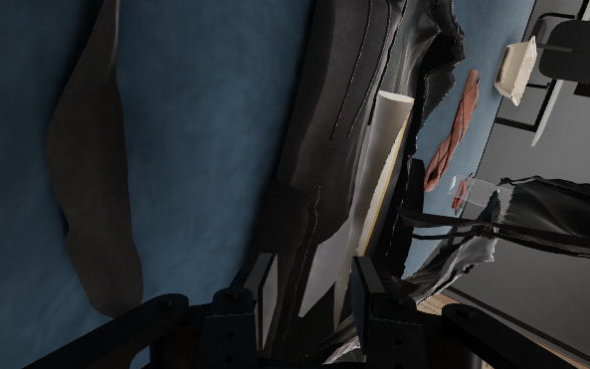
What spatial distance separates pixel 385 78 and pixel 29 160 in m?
0.27

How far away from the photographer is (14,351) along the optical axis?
0.16 m

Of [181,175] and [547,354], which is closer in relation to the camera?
[547,354]

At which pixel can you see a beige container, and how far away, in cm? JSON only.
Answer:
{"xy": [519, 68], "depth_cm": 74.6}

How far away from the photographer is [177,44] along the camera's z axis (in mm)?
169

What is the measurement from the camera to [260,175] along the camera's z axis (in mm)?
253

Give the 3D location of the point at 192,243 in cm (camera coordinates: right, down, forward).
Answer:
(-6.2, 3.6, 22.3)

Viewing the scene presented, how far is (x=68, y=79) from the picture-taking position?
0.14m

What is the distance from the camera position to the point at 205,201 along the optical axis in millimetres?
219

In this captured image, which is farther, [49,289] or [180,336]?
[49,289]

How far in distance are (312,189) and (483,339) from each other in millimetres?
171

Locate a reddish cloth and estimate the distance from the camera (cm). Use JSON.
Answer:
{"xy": [446, 148], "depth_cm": 63.9}

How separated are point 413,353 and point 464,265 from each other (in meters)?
0.15

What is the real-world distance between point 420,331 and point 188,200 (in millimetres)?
155

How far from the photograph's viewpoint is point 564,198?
330 millimetres

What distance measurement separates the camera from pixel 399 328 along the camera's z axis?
0.09 meters

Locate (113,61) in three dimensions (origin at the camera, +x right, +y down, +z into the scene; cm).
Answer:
(-7.2, -4.9, 14.5)

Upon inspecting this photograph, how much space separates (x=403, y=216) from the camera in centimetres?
21.3

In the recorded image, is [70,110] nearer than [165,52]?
Yes
